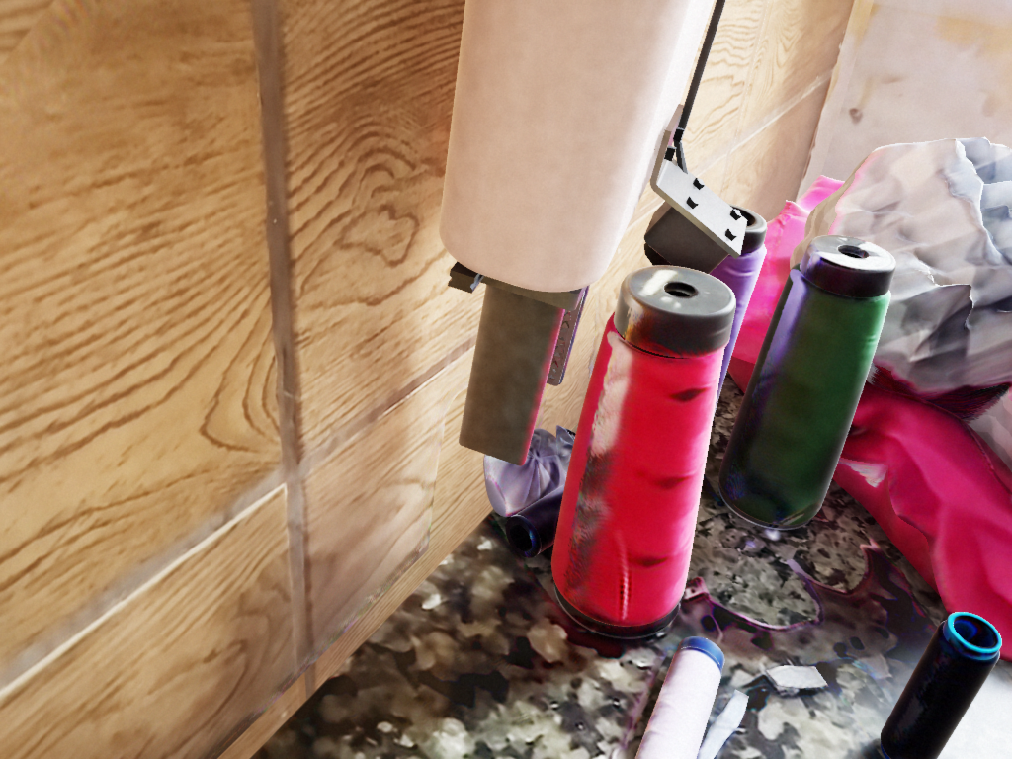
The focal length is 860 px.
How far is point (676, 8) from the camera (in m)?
0.189
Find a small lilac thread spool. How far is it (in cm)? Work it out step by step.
Location: (685, 685)
Opposite edges: (659, 694), (709, 713)
Apparent size = √((709 − 659)² + (713 − 694)²) = 53 px
Real size ≈ 1.6 cm
Distance = focal length × real size ÷ apparent size = 860 × 1.6 ÷ 53 = 26.0 cm
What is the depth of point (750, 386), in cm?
34.7
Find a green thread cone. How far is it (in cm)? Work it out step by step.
Location: (811, 358)
Opposite edges: (759, 525), (854, 238)
Apparent size = √((854 − 759)² + (525 − 238)²) = 302 px
Real size ≈ 12.1 cm
Distance = focal length × real size ÷ apparent size = 860 × 12.1 ÷ 302 = 34.5 cm
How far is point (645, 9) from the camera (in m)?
0.184
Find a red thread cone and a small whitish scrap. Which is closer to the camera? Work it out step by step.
Red thread cone: pixel (659, 326), depth ≈ 24.3 cm
Small whitish scrap: pixel (810, 677), depth ≈ 29.5 cm
Depths: 24.3 < 29.5
Closer to the camera: red thread cone
